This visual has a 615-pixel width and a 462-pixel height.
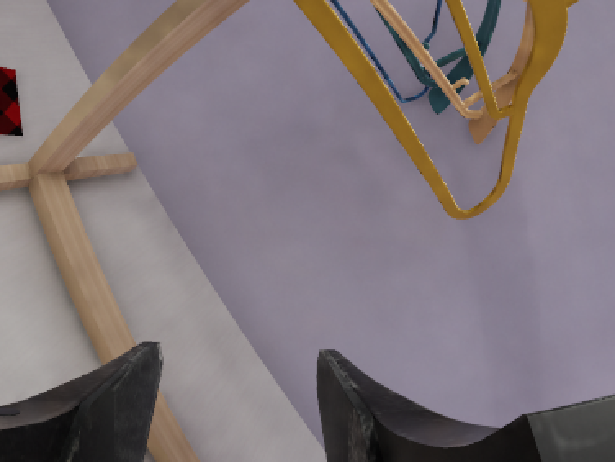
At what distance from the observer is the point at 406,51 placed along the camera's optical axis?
0.318 metres

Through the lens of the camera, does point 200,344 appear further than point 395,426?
Yes

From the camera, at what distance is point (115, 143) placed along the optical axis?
523 millimetres

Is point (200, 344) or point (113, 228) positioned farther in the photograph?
point (200, 344)

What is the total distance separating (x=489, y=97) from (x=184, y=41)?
0.226 meters

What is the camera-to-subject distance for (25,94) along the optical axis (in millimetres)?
416

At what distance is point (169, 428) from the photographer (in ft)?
1.276

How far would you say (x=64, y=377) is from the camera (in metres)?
0.341

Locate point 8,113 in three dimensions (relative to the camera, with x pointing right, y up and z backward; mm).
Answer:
(-331, 136, -381)

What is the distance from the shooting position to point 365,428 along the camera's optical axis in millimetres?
78

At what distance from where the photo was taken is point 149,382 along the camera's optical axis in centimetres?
12.1

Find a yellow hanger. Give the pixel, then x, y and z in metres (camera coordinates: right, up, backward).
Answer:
(545, 31), at (0.144, 0.118, -0.208)

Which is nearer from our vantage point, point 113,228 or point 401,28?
point 401,28

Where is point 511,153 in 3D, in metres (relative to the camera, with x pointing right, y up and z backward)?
(0.164, 0.062, -0.312)

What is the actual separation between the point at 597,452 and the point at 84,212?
1.640 feet

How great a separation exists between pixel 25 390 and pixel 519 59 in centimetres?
52.2

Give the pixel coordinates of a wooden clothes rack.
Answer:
(84,289)

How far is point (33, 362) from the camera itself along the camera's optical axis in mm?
319

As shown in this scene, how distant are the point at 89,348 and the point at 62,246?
0.107 m
